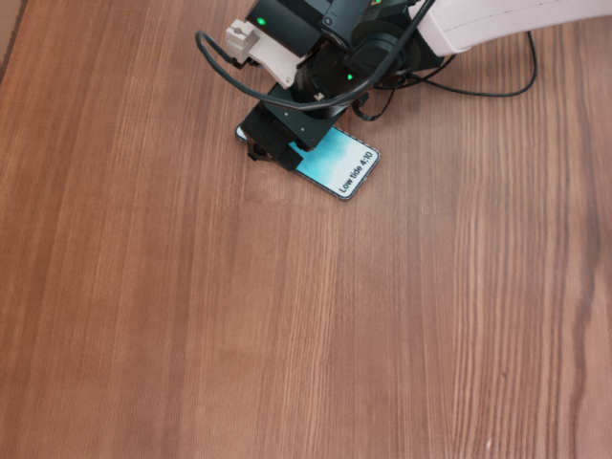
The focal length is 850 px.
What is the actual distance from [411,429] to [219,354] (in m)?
0.190

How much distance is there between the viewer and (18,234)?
0.843 meters

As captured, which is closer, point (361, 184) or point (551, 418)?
point (551, 418)

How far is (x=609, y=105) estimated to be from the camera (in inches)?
37.43

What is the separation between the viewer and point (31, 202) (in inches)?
33.89

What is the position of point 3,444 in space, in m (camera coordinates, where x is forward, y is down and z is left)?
(0.744, 0.189, 0.266)

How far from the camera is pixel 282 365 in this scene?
2.590 feet

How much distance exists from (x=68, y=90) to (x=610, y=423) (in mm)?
652

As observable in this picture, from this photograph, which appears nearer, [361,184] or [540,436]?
[540,436]

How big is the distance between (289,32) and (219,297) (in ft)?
0.876

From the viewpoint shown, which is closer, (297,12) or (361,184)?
(297,12)

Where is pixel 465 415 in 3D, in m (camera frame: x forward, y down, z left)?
(0.774, 0.170, -0.146)

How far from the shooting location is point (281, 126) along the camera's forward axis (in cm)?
79.2

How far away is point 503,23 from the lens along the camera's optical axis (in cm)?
60.1

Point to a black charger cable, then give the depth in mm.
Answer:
[406, 85], 930 mm

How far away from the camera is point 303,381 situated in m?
0.783

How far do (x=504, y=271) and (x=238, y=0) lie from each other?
0.447 meters

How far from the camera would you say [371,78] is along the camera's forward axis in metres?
0.622
